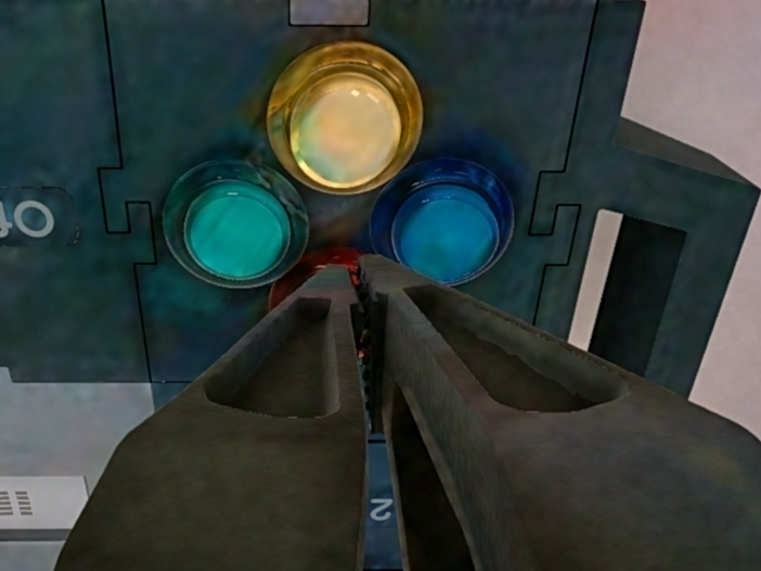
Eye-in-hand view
Point (74, 273), relative to the gripper: left side or right side?
1. right 2. left
2.
What is the remaining forward travel for the fingers to reach point (74, 273)?
1. 3 cm 2. 6 cm 3. 4 cm
3.
